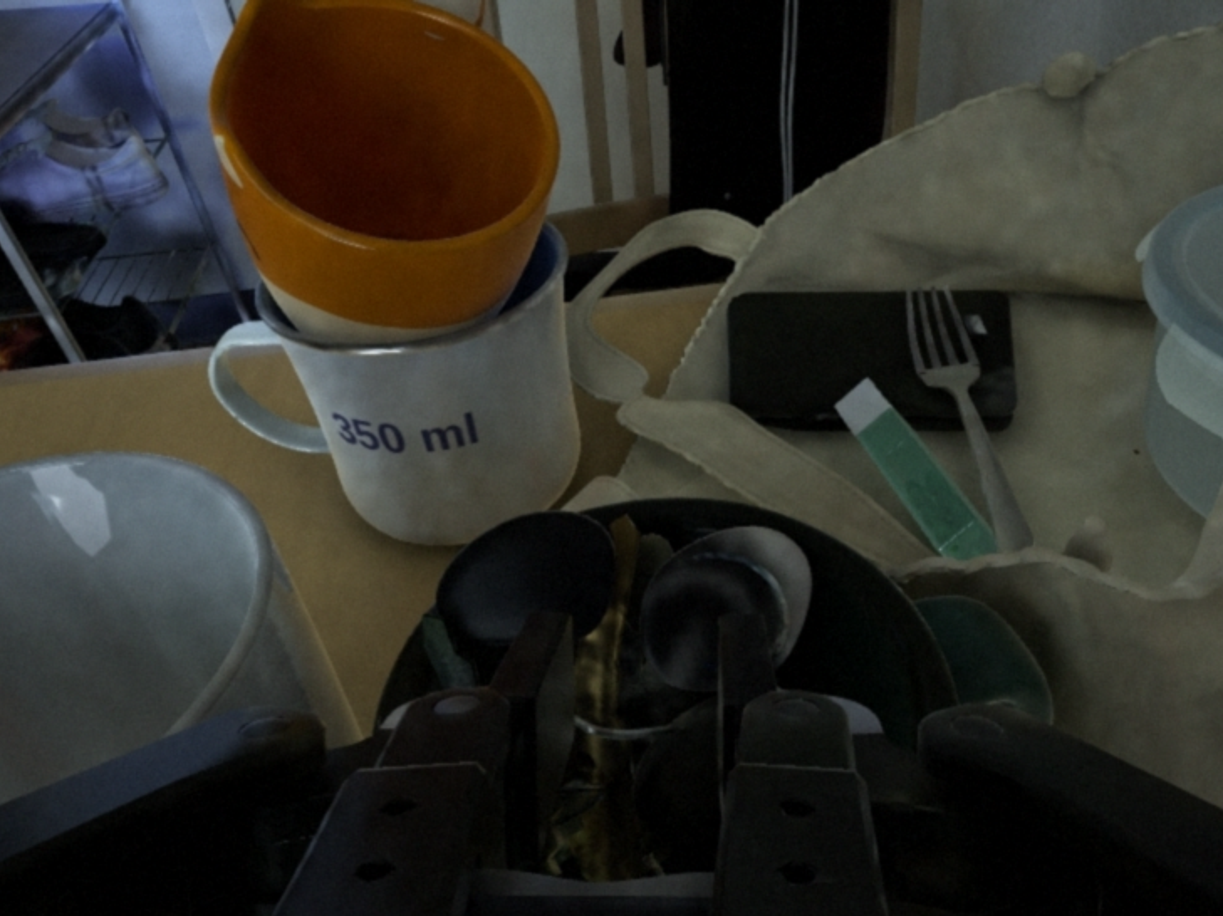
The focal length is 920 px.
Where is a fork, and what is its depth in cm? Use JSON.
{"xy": [943, 378], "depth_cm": 34.9}
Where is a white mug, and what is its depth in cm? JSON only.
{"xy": [463, 416], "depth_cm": 28.5}
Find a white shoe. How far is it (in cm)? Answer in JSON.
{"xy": [59, 173], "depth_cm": 131.2}
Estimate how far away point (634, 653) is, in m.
0.18
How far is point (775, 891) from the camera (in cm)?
6.2
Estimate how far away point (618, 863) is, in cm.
19.2
